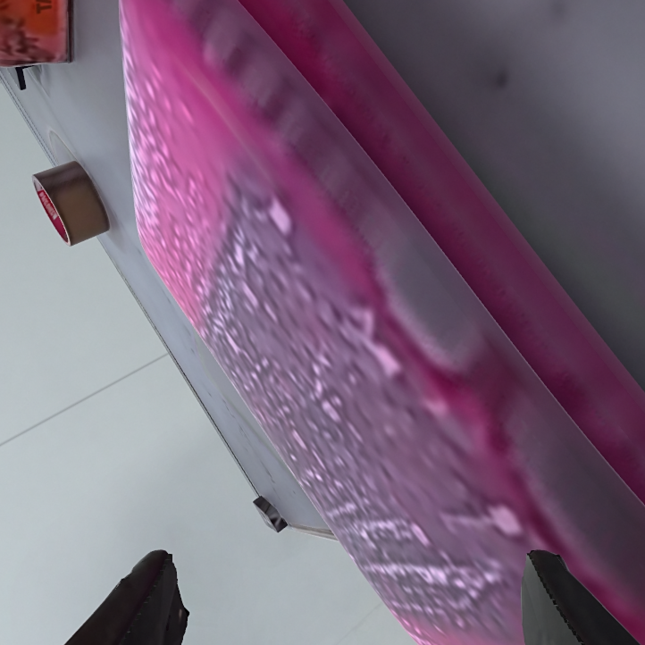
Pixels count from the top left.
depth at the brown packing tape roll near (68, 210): 24.5 inches.
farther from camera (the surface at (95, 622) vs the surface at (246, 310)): The surface at (246, 310).
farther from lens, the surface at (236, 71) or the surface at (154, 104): The surface at (154, 104).
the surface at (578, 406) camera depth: 6.5 inches.
